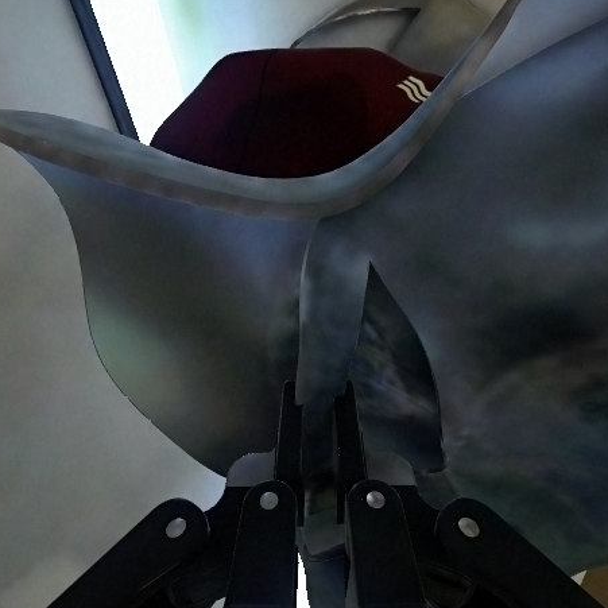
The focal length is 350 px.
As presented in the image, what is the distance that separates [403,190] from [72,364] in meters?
0.244

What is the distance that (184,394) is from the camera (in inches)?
6.48

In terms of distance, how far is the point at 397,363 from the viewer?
4.81 inches

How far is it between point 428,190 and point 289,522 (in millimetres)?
78

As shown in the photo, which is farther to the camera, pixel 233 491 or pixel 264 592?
pixel 233 491

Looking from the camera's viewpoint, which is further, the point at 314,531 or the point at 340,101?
the point at 340,101

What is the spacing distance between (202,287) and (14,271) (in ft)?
0.493

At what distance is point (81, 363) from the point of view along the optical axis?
24.2 cm

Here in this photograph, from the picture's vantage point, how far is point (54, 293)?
0.227 metres

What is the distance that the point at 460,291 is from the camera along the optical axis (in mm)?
83

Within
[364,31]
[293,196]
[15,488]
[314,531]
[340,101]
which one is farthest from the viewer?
[364,31]

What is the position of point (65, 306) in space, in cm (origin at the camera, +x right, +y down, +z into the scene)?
(-15.5, 0.2, 23.3)

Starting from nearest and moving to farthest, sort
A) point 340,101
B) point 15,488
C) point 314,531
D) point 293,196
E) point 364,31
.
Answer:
point 293,196 < point 314,531 < point 340,101 < point 15,488 < point 364,31

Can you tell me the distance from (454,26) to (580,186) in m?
0.206

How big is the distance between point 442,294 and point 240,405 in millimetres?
109

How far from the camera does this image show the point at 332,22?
0.230m

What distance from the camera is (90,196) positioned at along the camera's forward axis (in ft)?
0.371

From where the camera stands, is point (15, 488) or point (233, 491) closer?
point (233, 491)

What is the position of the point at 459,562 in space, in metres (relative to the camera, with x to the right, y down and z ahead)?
(0.030, 0.050, 0.066)

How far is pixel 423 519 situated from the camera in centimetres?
7.6

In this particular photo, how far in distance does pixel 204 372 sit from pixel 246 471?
7.7 centimetres

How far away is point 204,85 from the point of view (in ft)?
0.589

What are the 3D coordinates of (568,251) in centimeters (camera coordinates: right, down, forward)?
(5.1, -1.0, 6.8)
